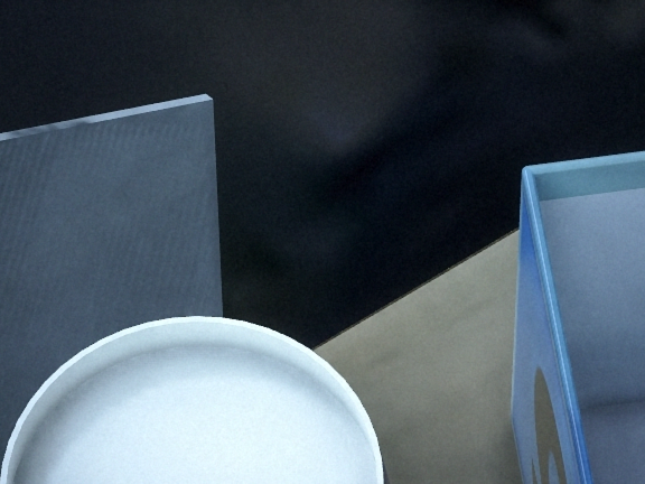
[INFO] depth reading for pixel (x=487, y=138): 5.7 ft
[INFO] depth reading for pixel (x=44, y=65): 5.8 ft
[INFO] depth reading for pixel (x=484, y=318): 2.2 ft
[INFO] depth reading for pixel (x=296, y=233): 5.6 ft
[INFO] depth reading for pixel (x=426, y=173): 5.6 ft
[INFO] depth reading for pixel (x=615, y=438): 2.2 ft
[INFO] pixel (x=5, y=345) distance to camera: 4.5 ft
